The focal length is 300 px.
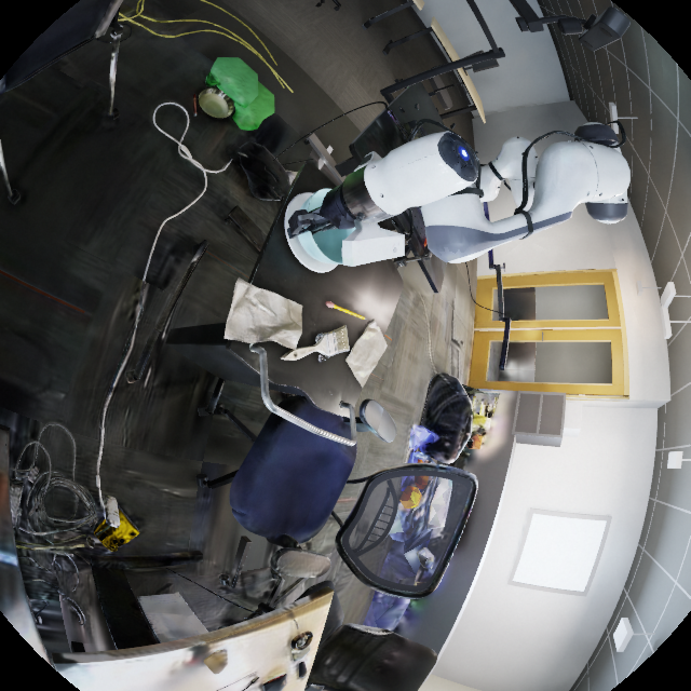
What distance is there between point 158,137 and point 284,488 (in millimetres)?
1463

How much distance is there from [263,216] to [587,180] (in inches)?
53.06

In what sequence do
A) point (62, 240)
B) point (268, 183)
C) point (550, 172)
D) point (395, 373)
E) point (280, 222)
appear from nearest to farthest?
point (550, 172) < point (280, 222) < point (62, 240) < point (268, 183) < point (395, 373)

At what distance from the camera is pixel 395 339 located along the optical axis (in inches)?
90.04

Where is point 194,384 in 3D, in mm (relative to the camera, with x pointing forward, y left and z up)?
(1100, 607, -159)

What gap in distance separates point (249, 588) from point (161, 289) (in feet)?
5.161

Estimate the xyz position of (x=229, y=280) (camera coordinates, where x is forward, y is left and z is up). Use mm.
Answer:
(1219, 505, 284)

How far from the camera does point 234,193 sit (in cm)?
120.6

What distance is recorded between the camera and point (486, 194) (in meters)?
0.747

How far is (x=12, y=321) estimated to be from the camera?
21.01 inches

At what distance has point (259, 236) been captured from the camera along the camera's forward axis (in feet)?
4.134

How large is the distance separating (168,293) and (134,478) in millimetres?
734

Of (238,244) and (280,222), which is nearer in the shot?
(280,222)

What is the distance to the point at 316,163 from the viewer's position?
1.608 metres

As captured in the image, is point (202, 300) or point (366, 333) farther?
point (202, 300)

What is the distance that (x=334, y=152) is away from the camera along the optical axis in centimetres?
172.6

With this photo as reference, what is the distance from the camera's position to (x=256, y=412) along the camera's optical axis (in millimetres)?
1331
